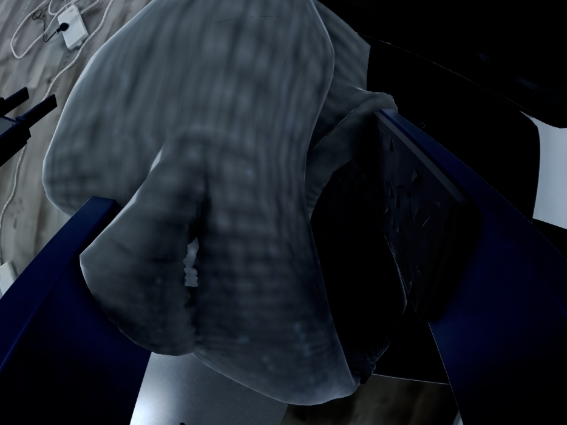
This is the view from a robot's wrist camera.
**Straight-line distance, the surface at <491, 153> to the surface at <332, 373>? No need to be exact.**
The 3D distance between the surface at <491, 153> and the surface at <332, 373> comes to 0.50 m.

**Distance of the cloth near <202, 142> from the lens? No need to be exact.**
The cloth near <202, 142> appears at a camera distance of 0.04 m.

**Compared with the surface at <34, 372>, is the surface at <332, 373> closer to the camera? Yes or no?**
No.

**please estimate depth for the surface at <491, 153>
No need to be exact.**
The camera sees the surface at <491, 153> at a depth of 0.42 m.

**how much further back is the surface at <399, 56> compared to the surface at <333, 310>
No need to be exact.**
Behind the surface at <333, 310>, at a greater camera distance, sits the surface at <399, 56>, by 0.33 m.

